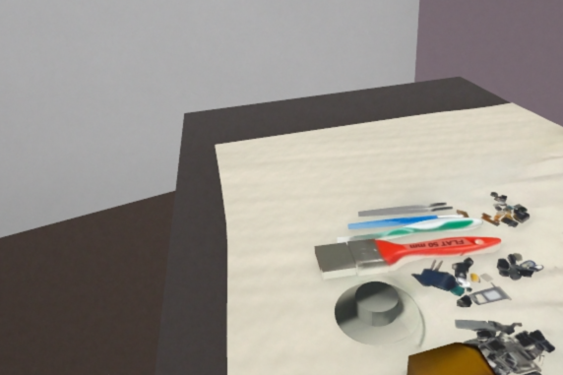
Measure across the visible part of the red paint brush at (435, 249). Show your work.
Physical size ≈ 20.4 cm
Endpoints: (318, 262), (500, 243)
Apparent size = √((500 − 318)² + (262 − 243)²) = 183 px
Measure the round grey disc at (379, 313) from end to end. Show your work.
Physical size ≈ 8.1 cm
Endpoints: (334, 313), (419, 313)
Apparent size = 419 − 334 = 85 px
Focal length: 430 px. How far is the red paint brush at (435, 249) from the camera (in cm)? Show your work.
Depth = focal length × physical size / apparent size = 430 × 20.4 / 183 = 47.9 cm
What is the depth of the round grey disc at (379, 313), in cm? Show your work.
Depth = focal length × physical size / apparent size = 430 × 8.1 / 85 = 41.0 cm
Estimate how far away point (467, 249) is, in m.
0.477
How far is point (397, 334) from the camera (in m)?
0.394
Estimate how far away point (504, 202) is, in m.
0.567
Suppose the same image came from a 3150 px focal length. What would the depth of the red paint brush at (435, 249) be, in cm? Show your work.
Depth = focal length × physical size / apparent size = 3150 × 20.4 / 183 = 351.1 cm
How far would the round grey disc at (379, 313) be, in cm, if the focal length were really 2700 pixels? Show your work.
Depth = focal length × physical size / apparent size = 2700 × 8.1 / 85 = 257.3 cm
